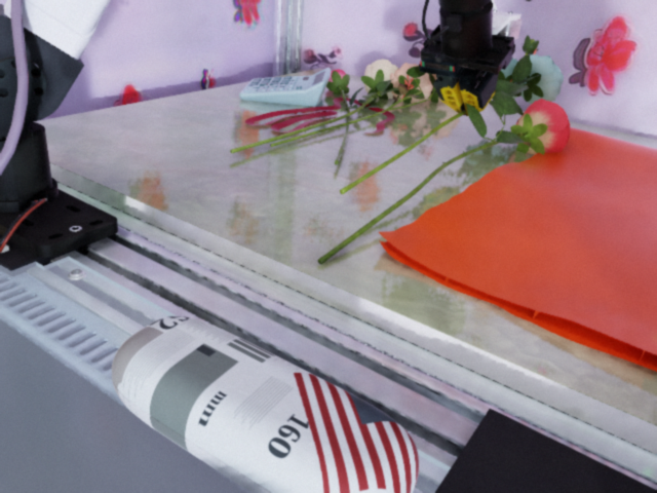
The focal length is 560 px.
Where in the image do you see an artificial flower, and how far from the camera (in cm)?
(543, 115), 72.7 cm

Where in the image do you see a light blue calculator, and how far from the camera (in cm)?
(306, 91), 87.7 cm

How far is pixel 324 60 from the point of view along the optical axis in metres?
1.18

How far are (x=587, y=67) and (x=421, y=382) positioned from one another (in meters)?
0.77

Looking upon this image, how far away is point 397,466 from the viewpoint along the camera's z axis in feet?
0.76

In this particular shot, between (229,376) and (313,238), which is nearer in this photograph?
(229,376)

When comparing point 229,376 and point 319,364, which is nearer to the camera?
point 229,376

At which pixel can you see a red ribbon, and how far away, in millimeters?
[339,100], 940 millimeters

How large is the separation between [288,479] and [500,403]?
0.17m

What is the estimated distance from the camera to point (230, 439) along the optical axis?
0.24m

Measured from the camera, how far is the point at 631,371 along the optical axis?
357 millimetres

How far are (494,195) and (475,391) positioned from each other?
0.28 m

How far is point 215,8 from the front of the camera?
101.4 centimetres

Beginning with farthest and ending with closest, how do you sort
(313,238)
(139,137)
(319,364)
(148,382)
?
(139,137), (313,238), (319,364), (148,382)

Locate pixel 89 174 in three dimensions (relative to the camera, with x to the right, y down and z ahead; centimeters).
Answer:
(-24.6, -7.5, 57.4)

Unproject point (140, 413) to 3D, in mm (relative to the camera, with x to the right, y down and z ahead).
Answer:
(-91, 80, 268)

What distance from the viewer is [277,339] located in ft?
1.18

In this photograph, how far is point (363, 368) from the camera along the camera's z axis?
34.2cm

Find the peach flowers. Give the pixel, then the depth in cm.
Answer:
(409, 77), 93.7 cm

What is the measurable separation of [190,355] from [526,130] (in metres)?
0.61

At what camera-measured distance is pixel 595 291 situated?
434 mm
